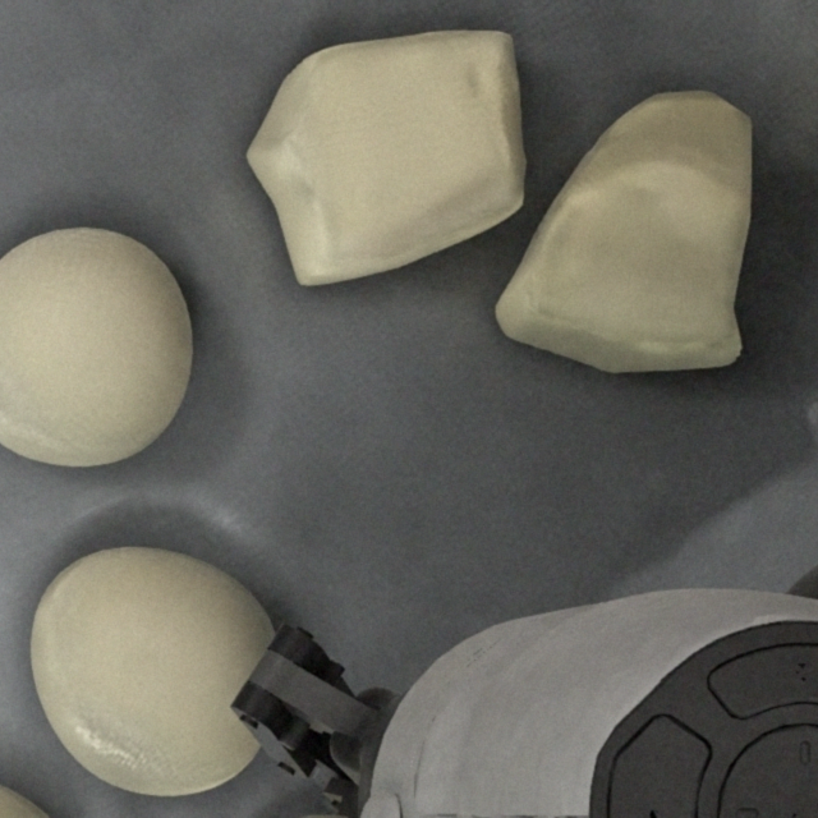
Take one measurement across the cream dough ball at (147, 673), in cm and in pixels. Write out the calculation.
Actual size: about 6.4 cm
Edges: (133, 790), (163, 549)
Size in pixels = sqrt((163 - 133)^2 + (790 - 549)^2) = 243 px
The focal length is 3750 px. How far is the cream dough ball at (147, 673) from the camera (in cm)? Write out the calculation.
Depth = focal length * actual size / size in pixels = 3750 * 6.4 / 243 = 98.8 cm
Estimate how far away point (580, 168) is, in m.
1.02
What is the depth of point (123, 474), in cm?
101.1
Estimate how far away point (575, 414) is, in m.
1.03
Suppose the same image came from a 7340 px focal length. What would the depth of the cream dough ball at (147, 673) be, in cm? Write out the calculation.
Depth = focal length * actual size / size in pixels = 7340 * 6.4 / 243 = 193.3 cm
